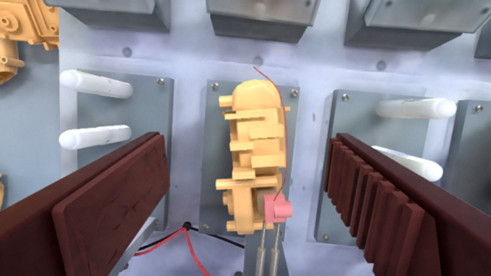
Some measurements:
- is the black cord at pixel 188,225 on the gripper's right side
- No
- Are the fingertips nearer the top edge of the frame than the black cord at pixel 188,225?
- Yes.
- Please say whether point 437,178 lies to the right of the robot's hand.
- Yes
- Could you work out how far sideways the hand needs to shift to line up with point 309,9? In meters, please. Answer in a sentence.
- The lateral move that lines the hand up with point 309,9 is 0.034 metres right.
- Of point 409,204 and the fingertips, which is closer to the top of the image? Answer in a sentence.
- The fingertips are nearer the top of the image than point 409,204.
